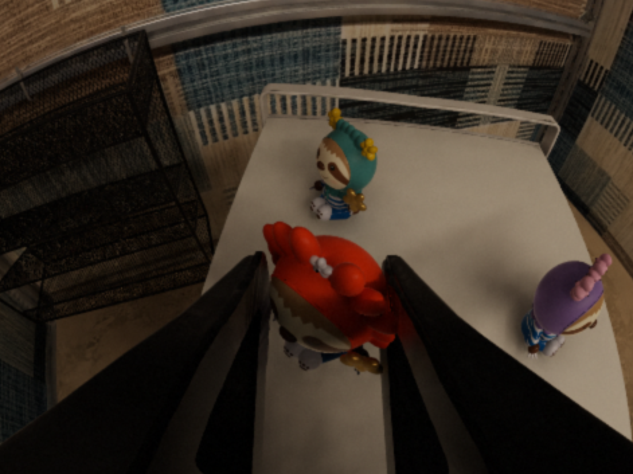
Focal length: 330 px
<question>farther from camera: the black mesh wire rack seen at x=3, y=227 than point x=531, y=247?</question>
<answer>yep</answer>
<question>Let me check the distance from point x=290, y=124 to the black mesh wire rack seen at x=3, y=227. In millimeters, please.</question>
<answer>Just about 427 millimeters.</answer>
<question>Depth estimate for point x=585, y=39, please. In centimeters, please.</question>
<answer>Around 43.3 centimeters.</answer>
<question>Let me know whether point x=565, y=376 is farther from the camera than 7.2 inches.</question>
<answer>nope</answer>
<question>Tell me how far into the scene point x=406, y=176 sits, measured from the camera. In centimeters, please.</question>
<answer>Around 17.6 centimeters.</answer>
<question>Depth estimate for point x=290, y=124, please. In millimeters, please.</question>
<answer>208 millimeters or so.</answer>
